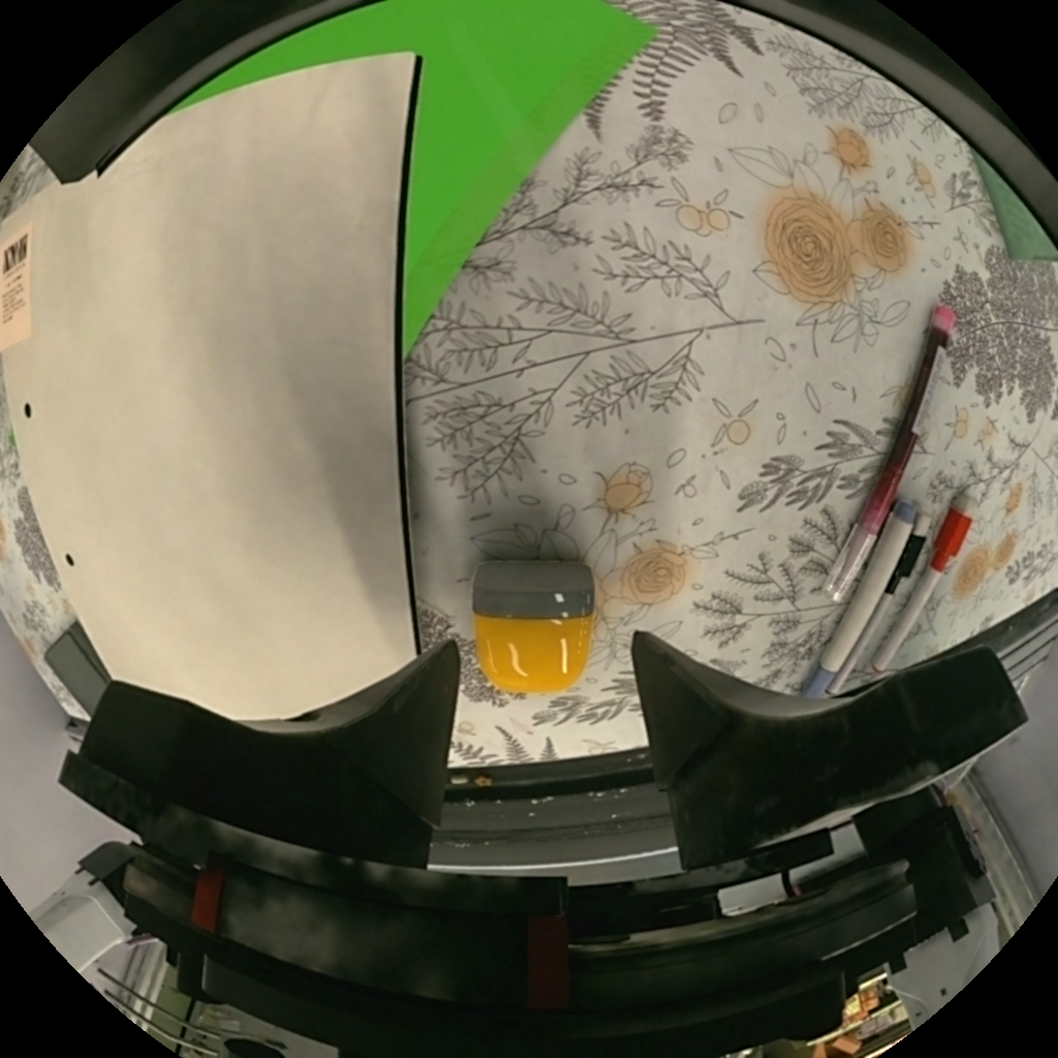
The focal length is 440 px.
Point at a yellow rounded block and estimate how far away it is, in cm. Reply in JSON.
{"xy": [507, 642], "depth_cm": 15.4}
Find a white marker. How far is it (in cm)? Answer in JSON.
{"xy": [895, 636], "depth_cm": 17.8}
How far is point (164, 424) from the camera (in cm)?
12.4
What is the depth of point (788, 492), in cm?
15.1
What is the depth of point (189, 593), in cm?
15.9
